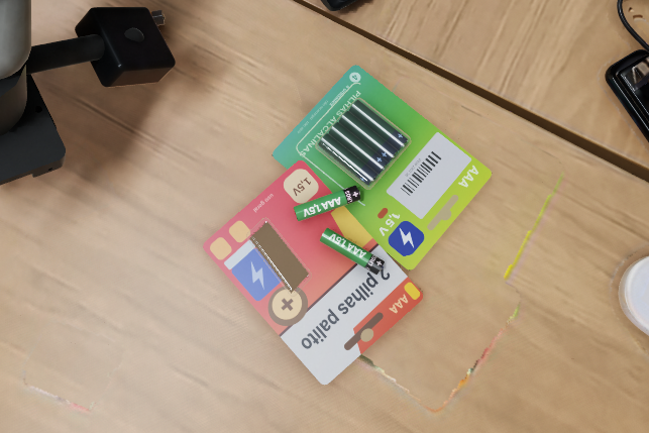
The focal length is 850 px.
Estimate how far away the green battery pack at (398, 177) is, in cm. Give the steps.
True span ≈ 12.2 cm
Edge pixels: (313, 107), (452, 222)
Span in pixels = √((452 - 313)² + (222 - 107)²) = 180 px
Depth = focal length × true span / span in pixels = 850 × 12.2 / 180 = 57.6 cm
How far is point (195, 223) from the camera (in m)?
0.557
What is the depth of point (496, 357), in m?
0.551
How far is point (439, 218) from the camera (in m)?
0.568
